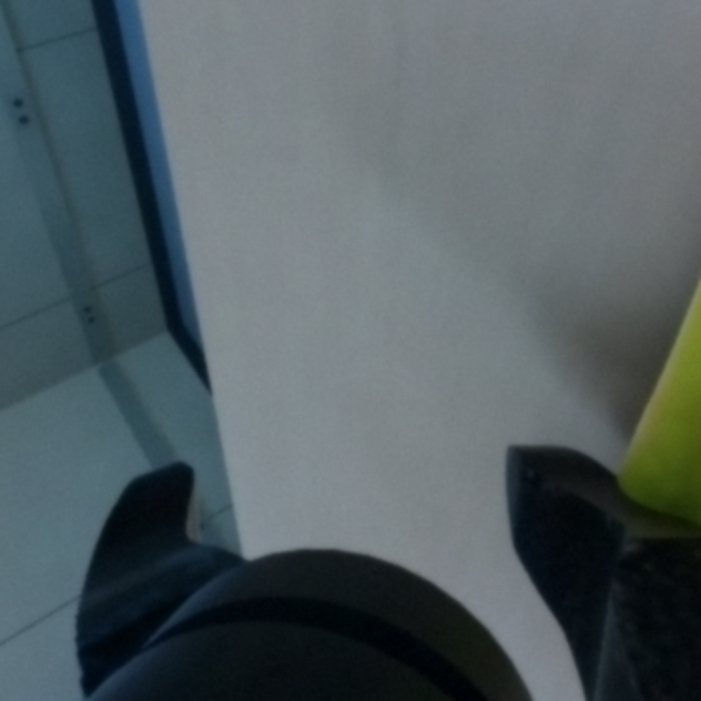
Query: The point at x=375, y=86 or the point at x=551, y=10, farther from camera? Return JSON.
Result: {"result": "point at x=375, y=86"}
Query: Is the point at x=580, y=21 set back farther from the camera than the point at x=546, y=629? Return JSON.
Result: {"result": false}
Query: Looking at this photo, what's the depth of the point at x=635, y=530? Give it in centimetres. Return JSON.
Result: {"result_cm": 6.6}
